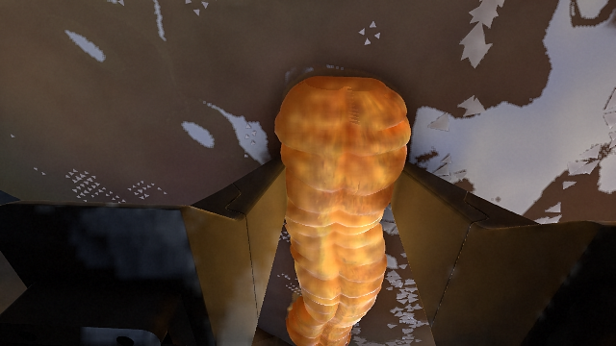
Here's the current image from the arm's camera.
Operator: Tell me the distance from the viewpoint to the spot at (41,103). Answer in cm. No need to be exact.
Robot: 9cm.
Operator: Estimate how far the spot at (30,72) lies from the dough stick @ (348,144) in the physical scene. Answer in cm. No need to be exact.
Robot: 10cm.
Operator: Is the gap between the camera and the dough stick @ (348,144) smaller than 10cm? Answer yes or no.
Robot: Yes.
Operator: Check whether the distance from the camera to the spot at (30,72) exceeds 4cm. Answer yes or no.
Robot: Yes.
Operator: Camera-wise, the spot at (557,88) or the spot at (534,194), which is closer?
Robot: The spot at (557,88).
